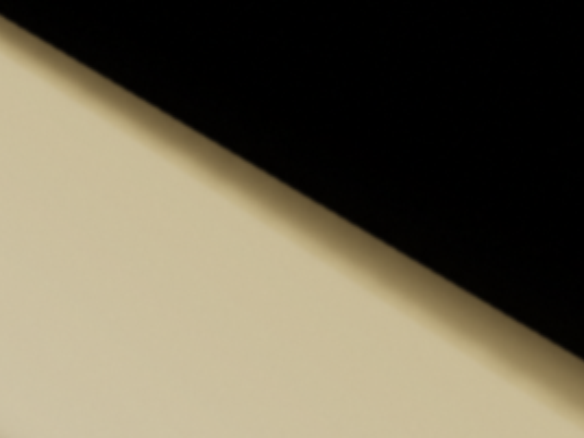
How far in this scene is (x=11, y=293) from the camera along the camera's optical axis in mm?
491

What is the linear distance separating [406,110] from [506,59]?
0.03 meters

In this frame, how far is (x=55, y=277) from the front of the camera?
473 millimetres

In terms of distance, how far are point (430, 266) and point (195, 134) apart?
0.04 m

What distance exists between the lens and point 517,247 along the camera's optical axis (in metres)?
0.39

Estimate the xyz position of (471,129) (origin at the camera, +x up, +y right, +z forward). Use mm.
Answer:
(12, 25, 367)

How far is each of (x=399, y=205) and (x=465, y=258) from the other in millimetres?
13

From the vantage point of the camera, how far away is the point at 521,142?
36.2 centimetres

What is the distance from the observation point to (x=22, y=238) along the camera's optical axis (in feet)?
1.54

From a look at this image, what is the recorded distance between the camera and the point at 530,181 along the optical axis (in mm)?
369

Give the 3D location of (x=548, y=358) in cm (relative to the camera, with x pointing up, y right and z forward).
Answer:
(-2.1, 3.9, 40.0)

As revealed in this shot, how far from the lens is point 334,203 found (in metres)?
0.41

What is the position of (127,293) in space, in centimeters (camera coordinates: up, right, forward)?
(-1.3, -2.8, 45.9)

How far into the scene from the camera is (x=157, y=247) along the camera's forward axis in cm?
43.8

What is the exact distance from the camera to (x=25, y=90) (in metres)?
0.42
